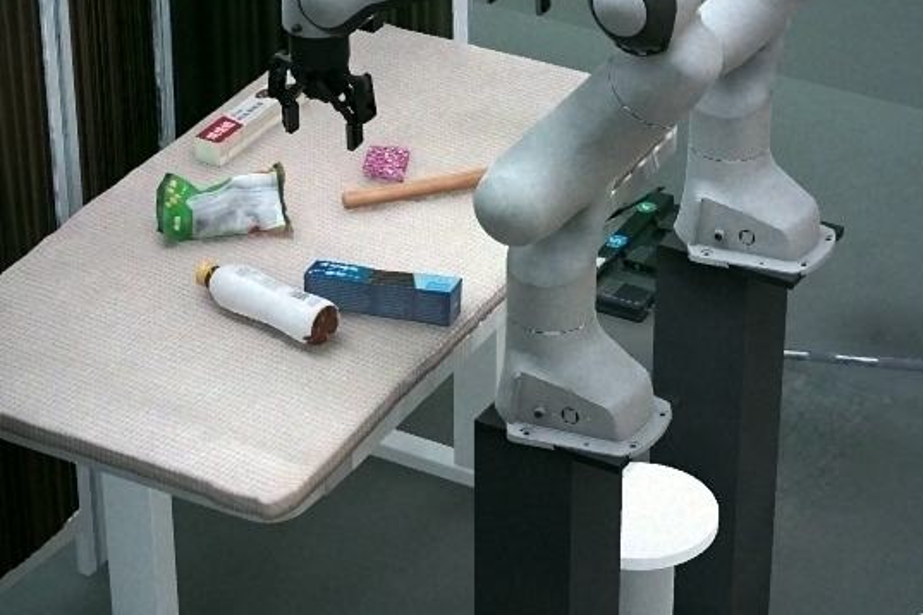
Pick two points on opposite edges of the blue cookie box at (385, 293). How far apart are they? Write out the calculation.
Physical span ≈ 20.9 cm
Edges: (304, 283), (460, 303)
Span in the image = √((460 - 304)² + (303 - 283)²) = 157 px
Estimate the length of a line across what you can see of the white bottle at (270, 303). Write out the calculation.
Physical span ≈ 5.6 cm
Edges: (263, 321), (280, 282)
Span in the image = √((280 - 263)² + (321 - 282)²) = 43 px
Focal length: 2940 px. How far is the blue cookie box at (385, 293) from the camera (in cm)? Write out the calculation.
Depth = focal length · physical span / span in the image = 2940 · 20.9 / 157 = 391.4 cm
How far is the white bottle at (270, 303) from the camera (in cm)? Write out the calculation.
Depth = focal length · physical span / span in the image = 2940 · 5.6 / 43 = 382.9 cm
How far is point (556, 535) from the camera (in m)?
3.685
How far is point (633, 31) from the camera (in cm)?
324.5
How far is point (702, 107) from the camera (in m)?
3.938
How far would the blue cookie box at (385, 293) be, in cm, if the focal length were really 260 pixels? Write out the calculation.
Depth = focal length · physical span / span in the image = 260 · 20.9 / 157 = 34.6 cm
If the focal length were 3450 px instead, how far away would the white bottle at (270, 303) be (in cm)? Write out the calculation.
Depth = focal length · physical span / span in the image = 3450 · 5.6 / 43 = 449.3 cm
